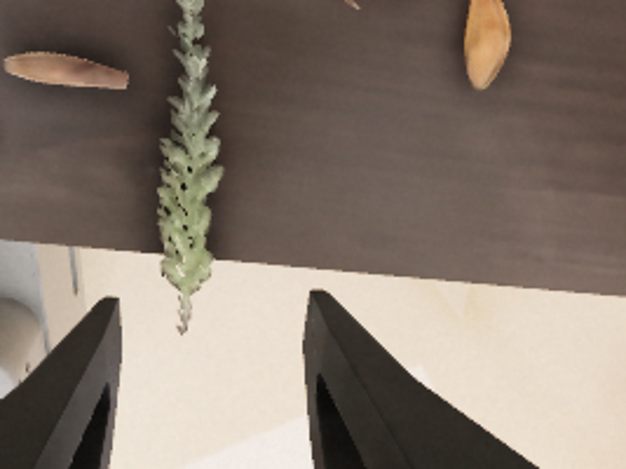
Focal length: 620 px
> Give me the direct distance from point (125, 99) to the small dried orange leaf at pixel (493, 41). Don't use digits.
Ninety-one millimetres.
> Is the dry bract at pixel (33, 66) more than 80 millimetres from where the picture was taken? Reply YES or NO.
YES.
> how far is it the green sprig at pixel (202, 219) to the dry bract at pixel (33, 66)
Don't use digits.
Fifty-six millimetres.
> Compute the depth of the green sprig at pixel (202, 219) in camera coordinates. Don't use digits.
One hundred sixty millimetres.
> Which one is more distant from the lens: point (125, 99) or point (596, 160)?
Point (596, 160).
> Can you tell how far the small dried orange leaf at pixel (493, 41) is from the camera? Don't use digits.
One hundred fifty-four millimetres.
> Give an estimate of the distance between point (456, 205) and point (395, 238). Don't use digits.
Eighteen millimetres.
> Say the depth of point (456, 205). Don't use digits.
One hundred seventy-five millimetres.
